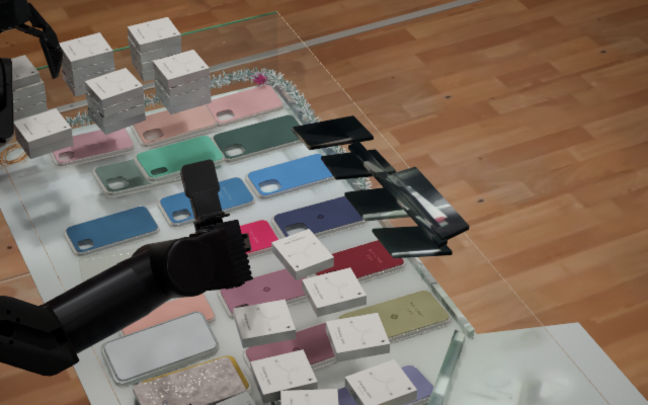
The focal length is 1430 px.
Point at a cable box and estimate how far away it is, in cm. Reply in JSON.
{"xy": [172, 51], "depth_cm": 263.5}
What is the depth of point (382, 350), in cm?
208.8
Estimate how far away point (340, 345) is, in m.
2.080
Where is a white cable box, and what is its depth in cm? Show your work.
Location: (379, 389)
Edge pixels: (353, 398), (407, 378)
Apparent size = √((407 - 353)² + (398 - 378)²) = 58 px
Actual size ≈ 8.2 cm
Distance = focal length · actual size / apparent size = 1430 · 8.2 / 58 = 202.2 cm
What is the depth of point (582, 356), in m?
2.323
